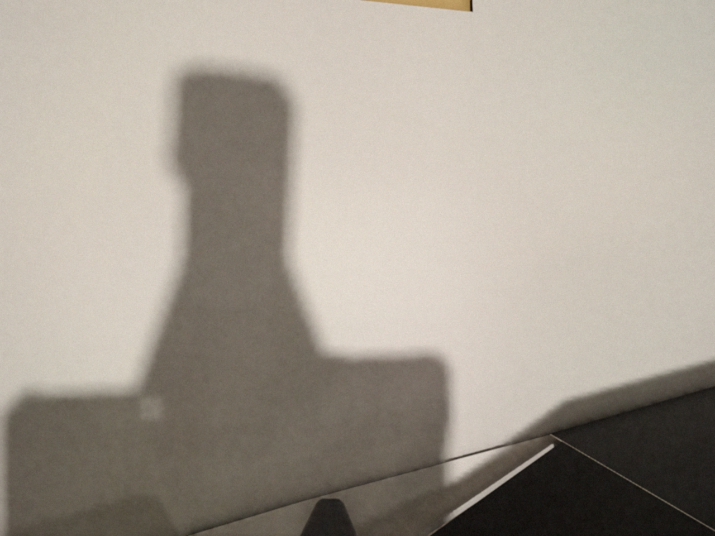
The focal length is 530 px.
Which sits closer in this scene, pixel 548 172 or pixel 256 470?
pixel 256 470

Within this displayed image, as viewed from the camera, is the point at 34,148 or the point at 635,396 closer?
the point at 34,148

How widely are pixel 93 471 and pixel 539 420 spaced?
116 mm

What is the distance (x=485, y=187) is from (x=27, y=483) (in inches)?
5.29

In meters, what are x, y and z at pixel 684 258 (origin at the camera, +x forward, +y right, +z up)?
(0.164, 0.100, 0.003)

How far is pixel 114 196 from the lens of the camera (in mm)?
126

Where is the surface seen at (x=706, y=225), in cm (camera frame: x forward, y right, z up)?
(16.6, 10.8, 1.3)

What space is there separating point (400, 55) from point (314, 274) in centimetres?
6.4

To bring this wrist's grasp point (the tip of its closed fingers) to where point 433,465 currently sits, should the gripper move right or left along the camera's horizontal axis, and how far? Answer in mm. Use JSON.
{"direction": "right", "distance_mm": 26}

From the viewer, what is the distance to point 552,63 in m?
0.155

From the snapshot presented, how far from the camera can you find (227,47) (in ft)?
0.438

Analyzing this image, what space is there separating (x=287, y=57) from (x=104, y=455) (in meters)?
0.107

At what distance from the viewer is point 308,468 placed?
0.444 ft

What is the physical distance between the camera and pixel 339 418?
137mm

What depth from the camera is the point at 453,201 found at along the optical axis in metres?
0.146

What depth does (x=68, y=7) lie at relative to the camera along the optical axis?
125 mm

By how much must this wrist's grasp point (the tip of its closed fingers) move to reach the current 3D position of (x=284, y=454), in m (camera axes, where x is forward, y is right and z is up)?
(0.031, -0.013, 0.002)

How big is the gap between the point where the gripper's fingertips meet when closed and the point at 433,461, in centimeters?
4.8

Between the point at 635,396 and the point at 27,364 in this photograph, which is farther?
the point at 635,396

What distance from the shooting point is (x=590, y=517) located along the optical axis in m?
0.116

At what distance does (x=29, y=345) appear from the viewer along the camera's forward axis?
121 mm

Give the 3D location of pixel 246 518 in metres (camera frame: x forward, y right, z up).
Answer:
(0.130, -0.027, -0.061)

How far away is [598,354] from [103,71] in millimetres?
152

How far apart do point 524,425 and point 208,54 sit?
5.10 inches
